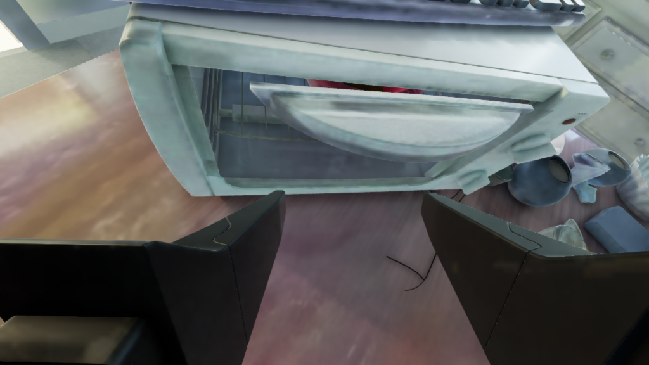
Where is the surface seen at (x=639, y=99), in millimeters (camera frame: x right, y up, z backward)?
(1341, 355, -1039)

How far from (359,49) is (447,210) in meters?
0.112

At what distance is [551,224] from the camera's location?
0.402 m

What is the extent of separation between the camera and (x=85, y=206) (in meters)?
0.255

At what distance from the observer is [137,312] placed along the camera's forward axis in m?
0.040

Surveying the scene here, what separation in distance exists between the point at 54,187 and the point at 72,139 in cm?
6.0

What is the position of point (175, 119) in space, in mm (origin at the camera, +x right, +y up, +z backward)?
(-93, 40, -153)

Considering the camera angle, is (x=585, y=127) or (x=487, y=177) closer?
(x=487, y=177)

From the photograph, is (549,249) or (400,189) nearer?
(549,249)

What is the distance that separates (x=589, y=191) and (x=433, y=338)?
16.33 inches

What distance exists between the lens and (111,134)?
0.294 meters

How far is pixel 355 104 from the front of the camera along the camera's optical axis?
0.144m

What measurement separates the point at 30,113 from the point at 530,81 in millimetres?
504

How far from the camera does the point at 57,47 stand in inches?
46.76

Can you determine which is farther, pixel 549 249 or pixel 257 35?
pixel 257 35

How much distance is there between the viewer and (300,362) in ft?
0.790

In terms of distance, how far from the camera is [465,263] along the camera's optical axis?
7.9 centimetres
